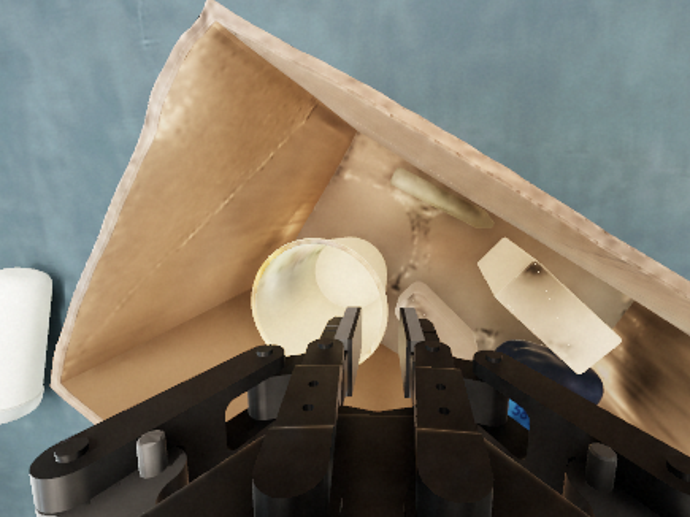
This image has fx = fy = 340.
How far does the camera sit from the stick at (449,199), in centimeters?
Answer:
Roughly 21.1cm.
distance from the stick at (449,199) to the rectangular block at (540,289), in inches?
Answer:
About 3.3in, straight-line.
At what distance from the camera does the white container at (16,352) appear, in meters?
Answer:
Around 0.311m.
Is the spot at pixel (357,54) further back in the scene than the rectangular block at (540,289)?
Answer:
yes
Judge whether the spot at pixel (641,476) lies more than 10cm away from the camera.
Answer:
no
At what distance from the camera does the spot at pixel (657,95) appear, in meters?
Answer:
0.182m.
